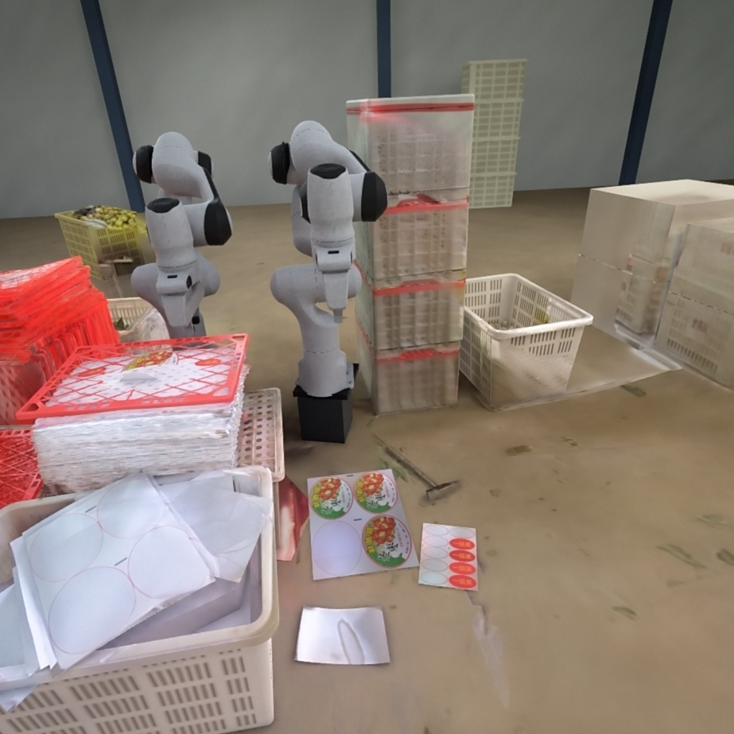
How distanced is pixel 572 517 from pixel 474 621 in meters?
0.408

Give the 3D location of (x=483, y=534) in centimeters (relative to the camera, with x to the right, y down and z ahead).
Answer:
(28.5, 40.9, 122.4)

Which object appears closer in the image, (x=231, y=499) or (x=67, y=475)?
(x=231, y=499)

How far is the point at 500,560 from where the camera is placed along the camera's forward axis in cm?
115.7

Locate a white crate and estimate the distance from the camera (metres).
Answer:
[412,142], 1.315 metres

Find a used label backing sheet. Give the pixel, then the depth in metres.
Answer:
(81, 592), 0.754 metres

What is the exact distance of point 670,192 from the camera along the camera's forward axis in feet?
6.557

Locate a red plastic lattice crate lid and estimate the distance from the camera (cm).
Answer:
[52, 413], 93.8 cm

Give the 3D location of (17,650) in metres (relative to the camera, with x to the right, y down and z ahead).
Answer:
(-0.513, 0.415, 0.720)

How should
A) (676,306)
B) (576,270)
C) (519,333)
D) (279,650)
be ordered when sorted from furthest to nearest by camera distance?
(576,270) → (676,306) → (519,333) → (279,650)

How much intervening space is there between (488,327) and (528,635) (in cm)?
88.9

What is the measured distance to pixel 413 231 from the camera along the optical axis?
56.08 inches

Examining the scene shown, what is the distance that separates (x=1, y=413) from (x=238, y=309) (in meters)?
1.415

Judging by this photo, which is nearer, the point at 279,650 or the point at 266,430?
the point at 279,650

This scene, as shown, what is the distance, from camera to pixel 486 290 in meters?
2.042

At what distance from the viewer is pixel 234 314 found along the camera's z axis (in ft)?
8.371

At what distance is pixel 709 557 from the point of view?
1152 millimetres

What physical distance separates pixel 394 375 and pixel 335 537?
595 millimetres

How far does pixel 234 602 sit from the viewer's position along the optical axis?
2.718ft

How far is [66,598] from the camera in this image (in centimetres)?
74.9
